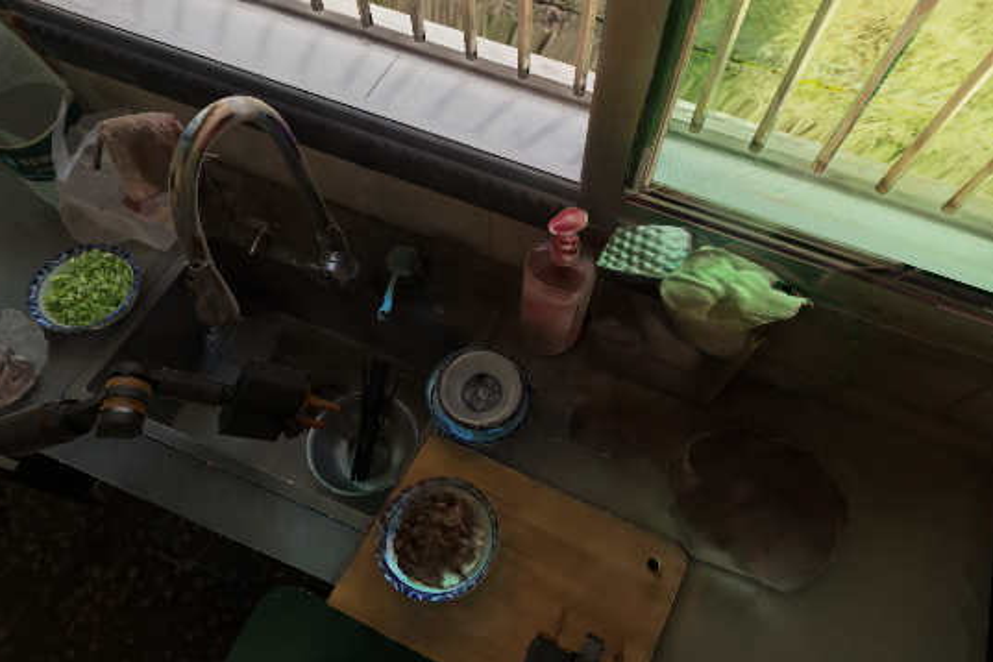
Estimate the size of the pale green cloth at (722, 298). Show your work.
True size ≈ 13.5 cm
Opposite edges: (679, 327), (766, 270)
Apparent size = √((766 − 679)² + (327 − 270)²) = 104 px
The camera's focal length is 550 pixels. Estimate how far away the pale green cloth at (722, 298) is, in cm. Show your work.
Depth = focal length × true size / apparent size = 550 × 13.5 / 104 = 71.4 cm
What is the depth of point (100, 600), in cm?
151.9
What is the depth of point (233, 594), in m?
1.538
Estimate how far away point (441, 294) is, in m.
1.020
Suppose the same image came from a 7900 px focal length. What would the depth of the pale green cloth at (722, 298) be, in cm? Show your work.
Depth = focal length × true size / apparent size = 7900 × 13.5 / 104 = 1025.5 cm
